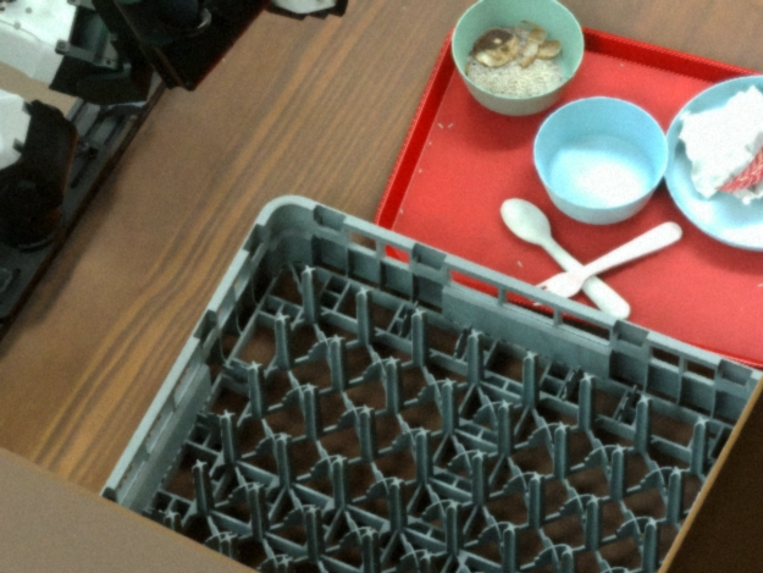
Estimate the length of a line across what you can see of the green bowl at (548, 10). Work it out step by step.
Physical size ≈ 11.6 cm
Edge pixels: (454, 58), (582, 58)
Size in the image = 582 - 454 = 128 px
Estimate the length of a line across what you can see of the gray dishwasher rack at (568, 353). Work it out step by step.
Physical size ≈ 44.5 cm
Edge pixels: (198, 321), (660, 544)
Size in the image = √((660 - 198)² + (544 - 321)²) = 513 px
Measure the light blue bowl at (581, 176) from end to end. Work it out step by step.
Physical size ≈ 12.2 cm
Edge pixels: (539, 129), (656, 188)
Size in the image = √((656 - 539)² + (188 - 129)²) = 131 px
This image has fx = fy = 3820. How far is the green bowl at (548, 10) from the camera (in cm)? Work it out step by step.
Distance = focal length · physical size / size in the image = 3820 · 11.6 / 128 = 346.2 cm
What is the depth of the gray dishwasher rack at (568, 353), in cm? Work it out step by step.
Distance = focal length · physical size / size in the image = 3820 · 44.5 / 513 = 331.4 cm
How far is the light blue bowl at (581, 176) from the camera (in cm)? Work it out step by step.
Distance = focal length · physical size / size in the image = 3820 · 12.2 / 131 = 355.8 cm
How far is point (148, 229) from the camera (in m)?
3.417
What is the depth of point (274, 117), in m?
3.478
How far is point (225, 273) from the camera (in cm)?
339.3
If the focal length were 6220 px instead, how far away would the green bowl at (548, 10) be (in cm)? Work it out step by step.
Distance = focal length · physical size / size in the image = 6220 · 11.6 / 128 = 563.7 cm
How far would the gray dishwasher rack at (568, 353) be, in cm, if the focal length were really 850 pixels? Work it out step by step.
Distance = focal length · physical size / size in the image = 850 · 44.5 / 513 = 73.7 cm
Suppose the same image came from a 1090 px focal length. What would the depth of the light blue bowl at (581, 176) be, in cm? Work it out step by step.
Distance = focal length · physical size / size in the image = 1090 · 12.2 / 131 = 101.5 cm
